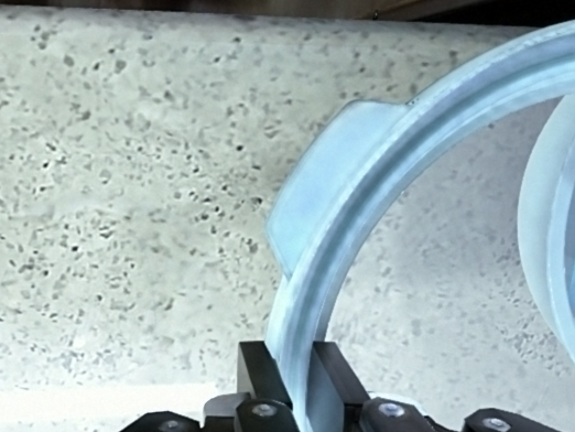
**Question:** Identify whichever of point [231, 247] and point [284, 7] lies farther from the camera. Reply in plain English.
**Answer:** Between point [231, 247] and point [284, 7], the greater distance from the camera belongs to point [284, 7].

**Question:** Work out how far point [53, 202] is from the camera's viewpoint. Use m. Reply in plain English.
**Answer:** Point [53, 202] sits 0.265m from the camera.

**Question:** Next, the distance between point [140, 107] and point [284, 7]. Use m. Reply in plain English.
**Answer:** A straight line from point [140, 107] to point [284, 7] would be 0.934m long.

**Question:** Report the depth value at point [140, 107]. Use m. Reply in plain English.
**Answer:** Point [140, 107] lies at roughly 0.271m from the camera.

